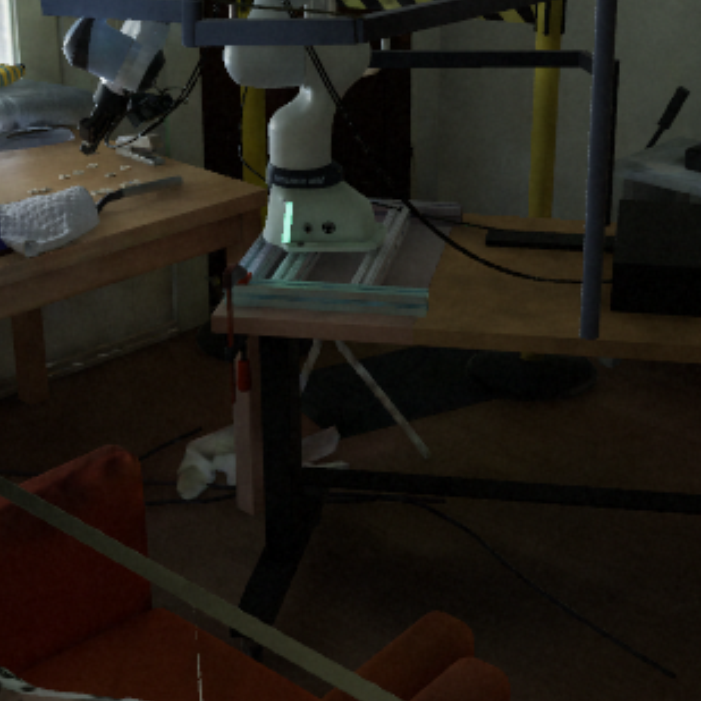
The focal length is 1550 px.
Q1. What's the additional depth of the spot at column 454, row 184 compared with the spot at column 670, row 296 (feet)?
A1. The additional distance from the camera to the spot at column 454, row 184, beyond the spot at column 670, row 296, is 7.9 feet.

Q2. I'd like the distance from the camera to the white towel near column 53, row 218. Answer in feet.
A2. The white towel near column 53, row 218 has a depth from the camera of 9.6 feet.

Q3. Camera distance of the spot at column 207, row 640 (feet)?
A3. Seen from the camera, the spot at column 207, row 640 lies at a depth of 7.3 feet.

Q4. In this photo, does the spot at column 570, row 121 lie less than 8 feet from the point the shot was taken from? (Y/N)
A4. N

Q5. the spot at column 262, row 132 or the spot at column 96, row 41 nearer to camera
A5. Out of the spot at column 262, row 132 and the spot at column 96, row 41, closest to the camera is the spot at column 96, row 41.

Q6. How far is the spot at column 509, row 618 from me, looking through this camera (feet)?
A6. From the viewpoint of this photo, the spot at column 509, row 618 is 10.1 feet away.

Q7. Give the 3D distance separating the spot at column 207, row 640 and the spot at column 454, row 184. Answer in feet.
A7. The Euclidean distance from the spot at column 207, row 640 to the spot at column 454, row 184 measures 9.7 feet.

